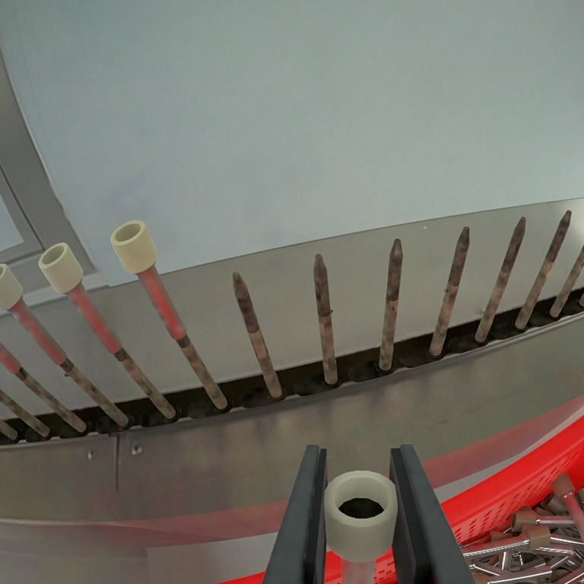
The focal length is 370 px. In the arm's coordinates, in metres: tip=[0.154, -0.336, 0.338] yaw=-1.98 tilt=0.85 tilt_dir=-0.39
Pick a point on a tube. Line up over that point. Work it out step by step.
Tube: at (537, 535)
Going straight down, the gripper lands at: (356, 549)
Offset right in the picture ≈ 0.161 m
Offset up in the picture ≈ -0.015 m (measured in the arm's xy plane; from this camera angle, the point appears above the landing spot)
Picture right, in the arm's axes = (cos(yaw), sin(yaw)) = (cos(-1.98), sin(-1.98)) = (-0.398, -0.917)
Picture up, in the arm's axes = (-sin(yaw), cos(yaw)) = (0.917, -0.398)
Move = offset right × picture right + offset up × picture up = 0.161 × (-0.398, -0.917) + (-0.015) × (0.917, -0.398) = (-0.078, -0.142) m
New position = tip + move = (0.154, -0.336) + (-0.078, -0.142) = (0.076, -0.478) m
Distance to move = √((-0.078)² + (-0.142)²) = 0.162 m
Already lined up (within 0.02 m)? 0.162 ≥ 0.02, so no
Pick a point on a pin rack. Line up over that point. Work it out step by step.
Pin rack: at (547, 265)
Going straight down, the gripper lands at: (356, 549)
Offset right in the picture ≈ 0.173 m
Offset up in the picture ≈ 0.190 m
Picture right, in the arm's axes = (cos(yaw), sin(yaw)) = (cos(-1.98), sin(-1.98)) = (-0.398, -0.917)
Picture up, in the arm's axes = (-sin(yaw), cos(yaw)) = (0.917, -0.398)
Move = offset right × picture right + offset up × picture up = 0.173 × (-0.398, -0.917) + 0.190 × (0.917, -0.398) = (0.105, -0.234) m
New position = tip + move = (0.154, -0.336) + (0.105, -0.234) = (0.259, -0.570) m
Distance to move = √(0.105² + (-0.234)²) = 0.256 m
Already lined up (within 0.02 m)? 0.256 ≥ 0.02, so no
